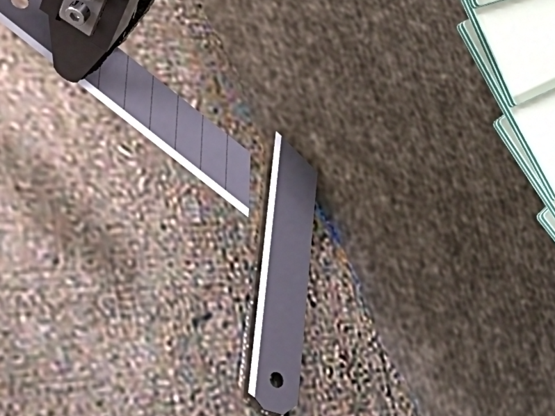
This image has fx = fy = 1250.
[request] Which of these two is further from the camera: the surface at (323, 65), the grey cutter blade near (224, 154)?
[reply] surface at (323, 65)
[request] Tell me which of the surface at (213, 199) and the surface at (479, 115) sits nearer to the lens.
[reply] surface at (213, 199)
[request] What's the depth of the surface at (338, 277) in this frame? Use inches. Round it. Number only.
[reply] 17
[request] In this picture, how far from the camera is the surface at (185, 325)? Use inches. Round it. Number only.
[reply] 15
[request] How far back from the lens is the surface at (178, 74)? Use inches. Round it. Number only.
[reply] 17
